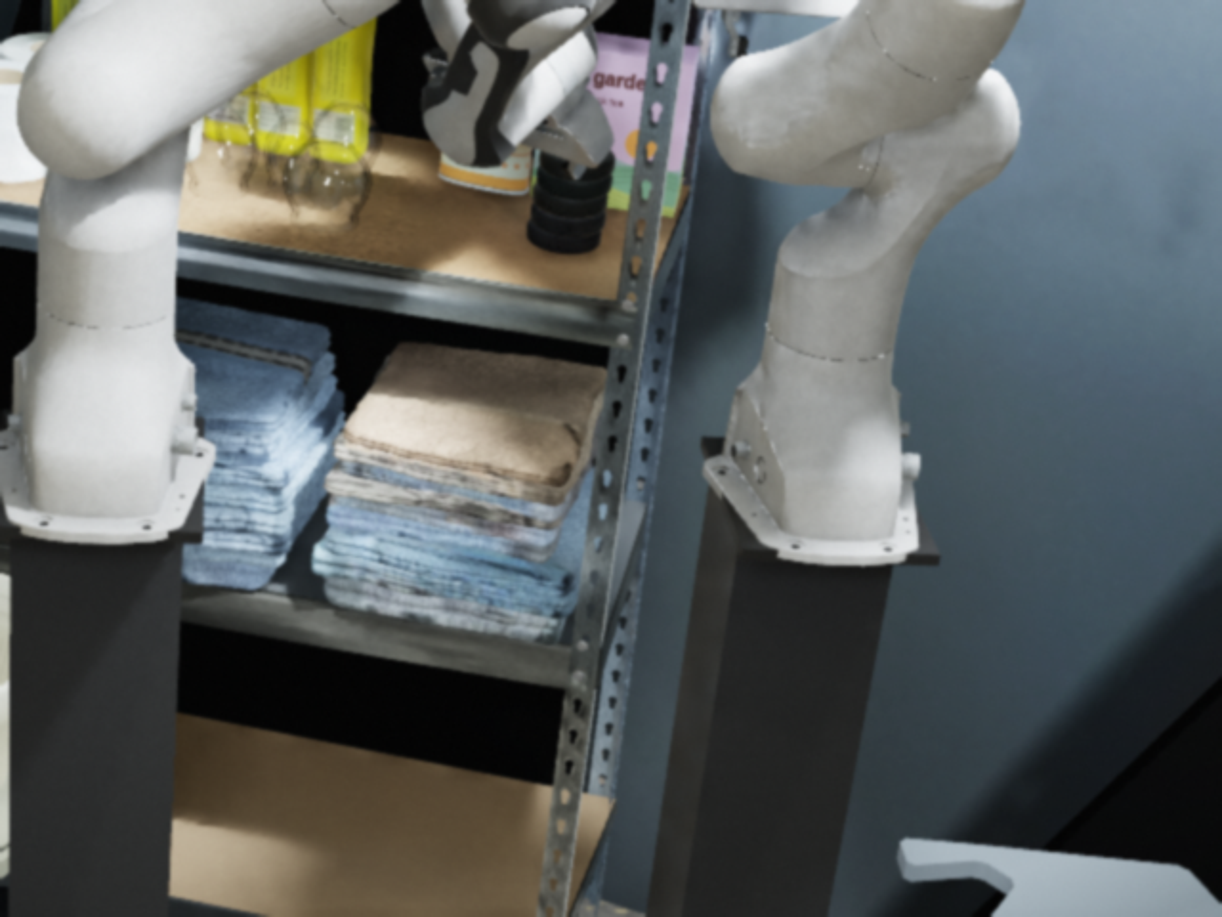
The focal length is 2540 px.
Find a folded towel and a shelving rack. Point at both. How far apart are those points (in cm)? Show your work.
Folded towel: at (394, 606), depth ≈ 272.3 cm
Shelving rack: at (386, 849), depth ≈ 308.3 cm
Gap across the image ≈ 31.7 cm
Depth gap = 308.3 − 272.3 = 36.0 cm
Total distance = √(gap across the image² + depth gap²) = √(31.7² + 36.0²) = 48.0 cm
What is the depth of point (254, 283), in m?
2.588
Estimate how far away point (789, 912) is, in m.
2.380
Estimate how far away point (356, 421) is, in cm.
263.3
